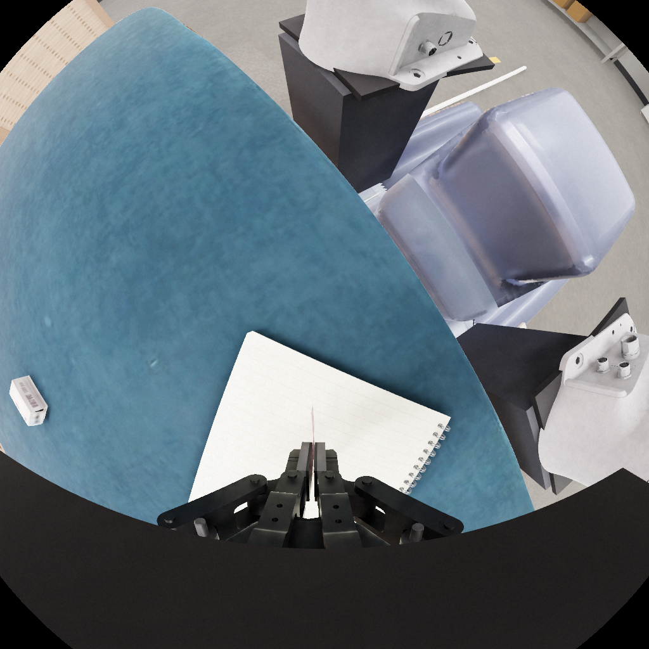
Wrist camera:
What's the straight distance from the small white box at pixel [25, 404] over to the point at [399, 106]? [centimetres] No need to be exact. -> ~59cm
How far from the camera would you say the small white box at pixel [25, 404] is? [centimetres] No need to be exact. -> ~20cm
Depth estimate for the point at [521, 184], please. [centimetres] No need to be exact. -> ~21cm
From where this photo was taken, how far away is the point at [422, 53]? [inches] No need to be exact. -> ~7in
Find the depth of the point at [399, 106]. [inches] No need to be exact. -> ~11in
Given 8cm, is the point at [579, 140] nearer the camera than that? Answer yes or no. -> no
